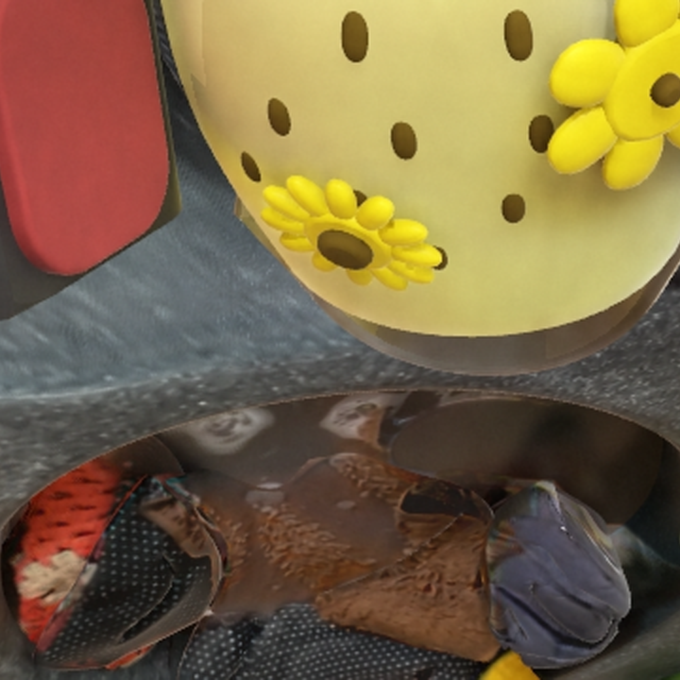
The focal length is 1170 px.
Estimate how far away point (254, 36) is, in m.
0.135
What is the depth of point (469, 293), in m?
0.172
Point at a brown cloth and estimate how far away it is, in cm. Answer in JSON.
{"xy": [412, 539], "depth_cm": 82.9}
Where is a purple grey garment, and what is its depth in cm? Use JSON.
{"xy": [543, 567], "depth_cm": 82.0}
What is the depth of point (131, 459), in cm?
70.4
